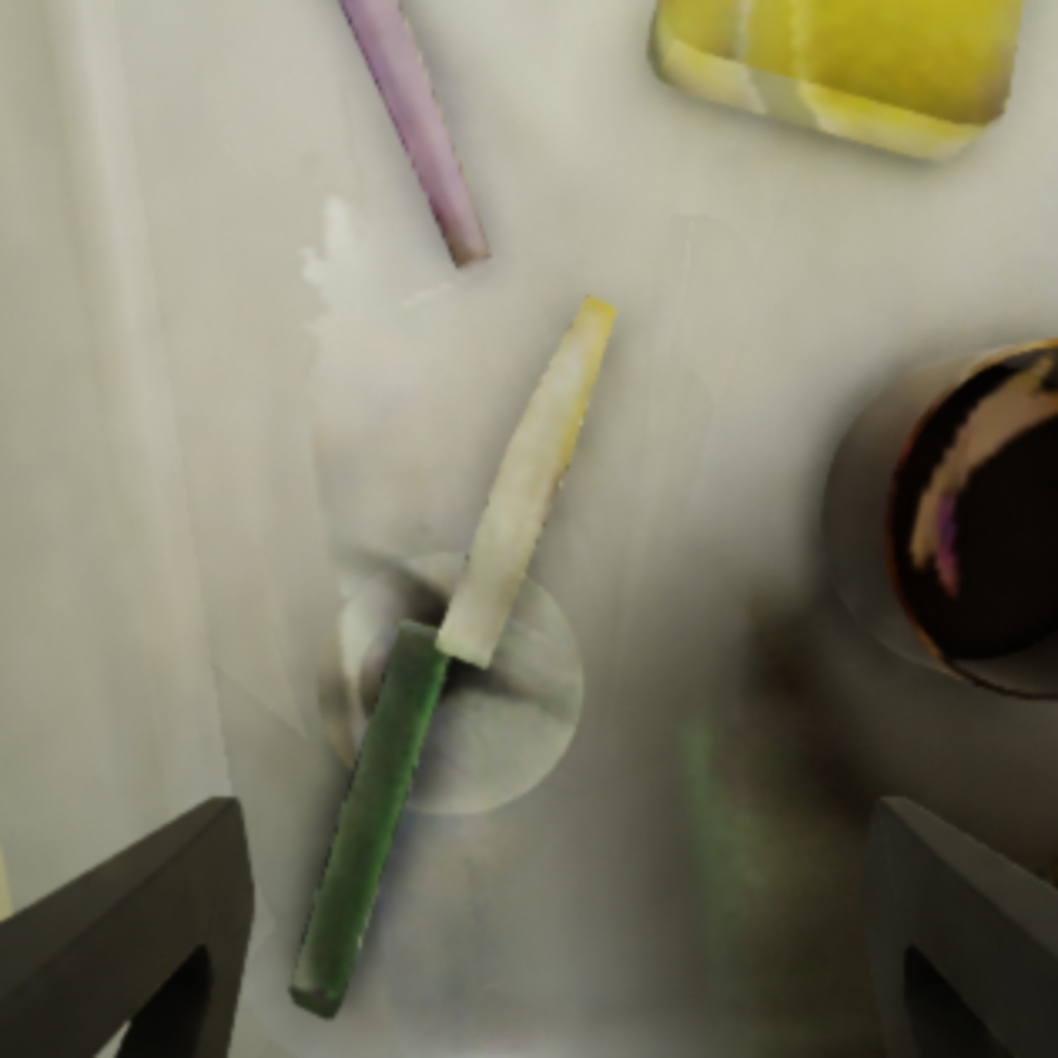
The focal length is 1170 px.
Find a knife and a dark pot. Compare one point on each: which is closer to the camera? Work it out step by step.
Knife: at (564, 406), depth ~ 25.8 cm
Dark pot: at (1009, 483), depth ~ 28.6 cm
Compare the depths: 25.8 < 28.6
Closer to the camera: knife
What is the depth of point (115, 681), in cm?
26.1
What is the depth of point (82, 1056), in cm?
8.0
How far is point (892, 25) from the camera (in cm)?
25.3
